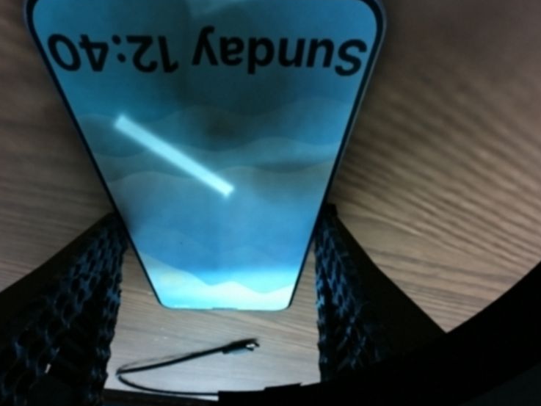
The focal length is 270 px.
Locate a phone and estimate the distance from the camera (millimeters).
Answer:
(183, 153), 76 millimeters

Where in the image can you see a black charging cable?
(192, 356)

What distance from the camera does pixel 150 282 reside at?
13.5 cm

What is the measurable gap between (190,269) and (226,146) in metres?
0.07

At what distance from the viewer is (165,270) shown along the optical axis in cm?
12.7

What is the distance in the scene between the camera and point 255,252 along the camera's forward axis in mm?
119

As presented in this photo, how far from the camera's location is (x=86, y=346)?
3.27 inches

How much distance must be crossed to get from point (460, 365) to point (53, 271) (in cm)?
8.6

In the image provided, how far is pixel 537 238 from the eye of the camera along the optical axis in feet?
0.45

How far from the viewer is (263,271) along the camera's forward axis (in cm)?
13.1

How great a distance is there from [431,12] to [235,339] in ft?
0.81

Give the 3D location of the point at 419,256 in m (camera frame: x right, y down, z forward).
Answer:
(0.070, 0.025, 0.145)

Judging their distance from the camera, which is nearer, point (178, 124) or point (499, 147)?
point (178, 124)

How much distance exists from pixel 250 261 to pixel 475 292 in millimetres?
140

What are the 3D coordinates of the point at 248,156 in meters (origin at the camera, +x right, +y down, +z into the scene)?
(-0.007, -0.014, 0.079)

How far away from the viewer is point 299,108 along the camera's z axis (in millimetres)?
69

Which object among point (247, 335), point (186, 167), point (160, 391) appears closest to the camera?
point (186, 167)

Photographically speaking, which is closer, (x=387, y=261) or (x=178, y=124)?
(x=178, y=124)

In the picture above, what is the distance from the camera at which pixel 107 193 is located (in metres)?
0.09
